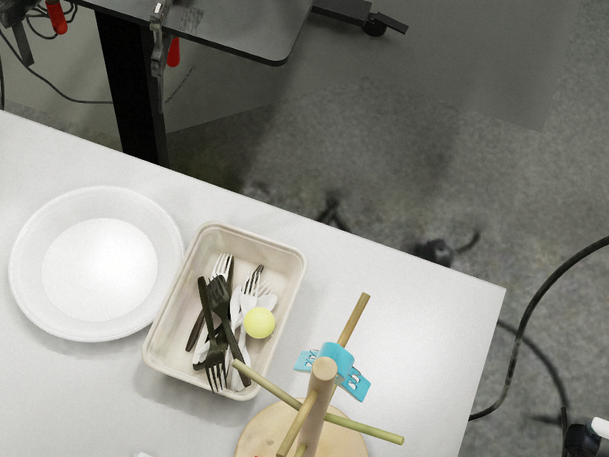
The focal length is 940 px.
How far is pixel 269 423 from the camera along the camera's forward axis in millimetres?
1153

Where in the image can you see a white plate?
[84, 234]

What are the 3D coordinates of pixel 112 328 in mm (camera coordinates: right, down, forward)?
(-244, 127, 1192)

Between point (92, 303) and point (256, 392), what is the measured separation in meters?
0.26

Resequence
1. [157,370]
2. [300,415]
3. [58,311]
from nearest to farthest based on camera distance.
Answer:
[300,415]
[157,370]
[58,311]

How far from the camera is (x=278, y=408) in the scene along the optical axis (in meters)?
1.16

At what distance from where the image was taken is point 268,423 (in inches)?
45.41

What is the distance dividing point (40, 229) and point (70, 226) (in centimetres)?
4.1

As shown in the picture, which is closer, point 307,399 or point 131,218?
point 307,399

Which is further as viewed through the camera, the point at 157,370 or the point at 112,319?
the point at 112,319

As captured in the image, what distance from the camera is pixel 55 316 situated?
120.1cm

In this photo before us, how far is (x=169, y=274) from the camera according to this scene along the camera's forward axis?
1.23m

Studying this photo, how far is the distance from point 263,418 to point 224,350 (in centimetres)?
9.6

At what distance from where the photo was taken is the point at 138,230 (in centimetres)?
128.0

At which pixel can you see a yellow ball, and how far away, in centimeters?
(258, 321), 117.7 centimeters

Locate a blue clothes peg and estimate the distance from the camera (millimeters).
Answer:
(342, 354), 870 millimeters

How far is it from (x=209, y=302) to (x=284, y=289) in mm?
103

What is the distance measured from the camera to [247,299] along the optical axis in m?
1.22

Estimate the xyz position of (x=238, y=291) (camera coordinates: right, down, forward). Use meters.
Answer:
(-0.086, 0.083, 1.229)

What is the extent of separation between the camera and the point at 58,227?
1.27m

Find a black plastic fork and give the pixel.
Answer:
(217, 357)
